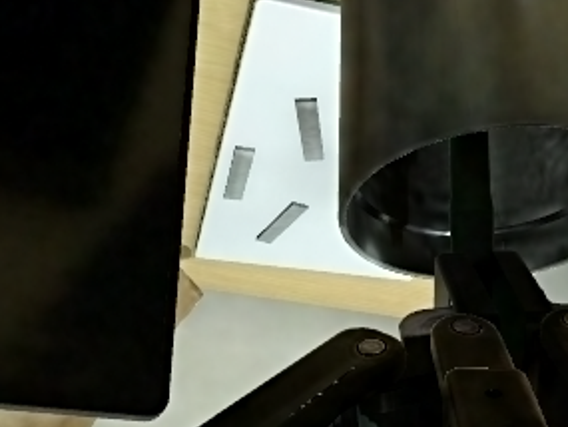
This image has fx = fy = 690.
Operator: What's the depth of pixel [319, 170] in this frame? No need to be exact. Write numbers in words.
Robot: Nineteen inches.
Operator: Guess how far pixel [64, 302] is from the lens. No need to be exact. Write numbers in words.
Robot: Seven inches.
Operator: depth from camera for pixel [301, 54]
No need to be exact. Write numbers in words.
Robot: Fifteen inches.
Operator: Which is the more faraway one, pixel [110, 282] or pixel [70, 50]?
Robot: Pixel [70, 50].
